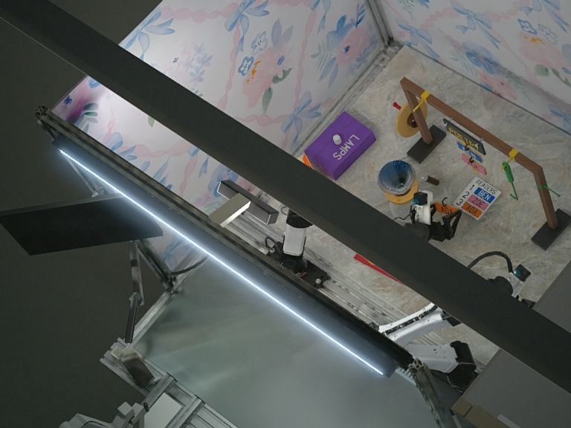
Q: distance between the list seen at (479, 183) and the point at (256, 321)? Answer in m. Reply in plain English. A straight line from the list seen at (479, 183) to the point at (256, 321) would be 0.75 m long.
distance from the blue ribbed dripper seen at (396, 174) to the point at (227, 393)? Answer in m. Reply in plain English. The 3D distance between the blue ribbed dripper seen at (396, 174) and the point at (227, 393) comes to 0.78 m.
I want to know how far the blue ribbed dripper seen at (396, 174) is from the camera. Answer in m. Reply in plain English. The blue ribbed dripper seen at (396, 174) sits 4.53 m from the camera.
Based on this photo, what's the distance between the point at (195, 295) and the lid seen at (346, 135)? Answer in m. Reply in plain English. The point at (195, 295) and the lid seen at (346, 135) sit about 0.65 m from each other.
